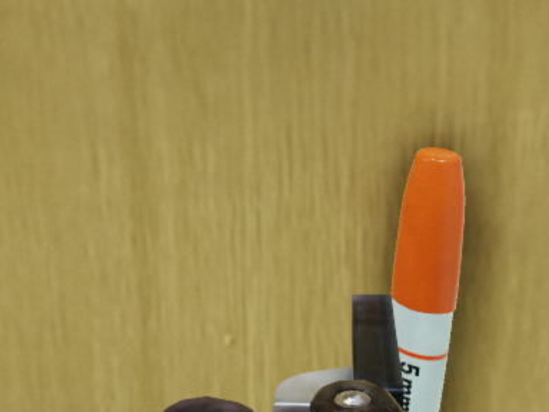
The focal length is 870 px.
> Say which of the point at 458,159 and the point at 543,258 is closer to the gripper's fingertips.
The point at 458,159
> Is the arm lined up on the point at 93,143, give or take 2 inches?
No
> By how much should the gripper move forward to bring its tips level with the point at 93,143?
4.8 inches
